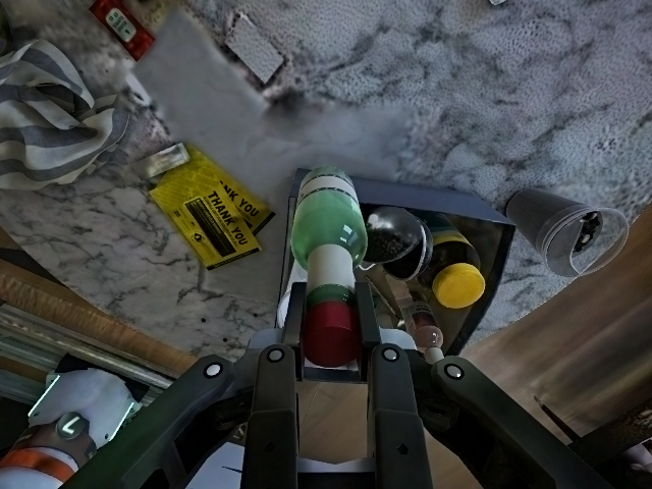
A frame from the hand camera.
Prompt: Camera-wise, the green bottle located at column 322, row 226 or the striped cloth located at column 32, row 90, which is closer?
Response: The green bottle.

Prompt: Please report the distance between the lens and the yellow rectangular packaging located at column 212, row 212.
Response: 46.3cm.

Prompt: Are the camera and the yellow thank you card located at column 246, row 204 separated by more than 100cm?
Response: No.

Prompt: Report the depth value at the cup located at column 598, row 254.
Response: 39.0cm.

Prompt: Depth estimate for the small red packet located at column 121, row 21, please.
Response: 34.2cm.

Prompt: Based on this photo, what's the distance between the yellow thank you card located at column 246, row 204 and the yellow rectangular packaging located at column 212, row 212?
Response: 5.4cm.

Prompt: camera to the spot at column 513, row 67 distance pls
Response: 37.8cm.

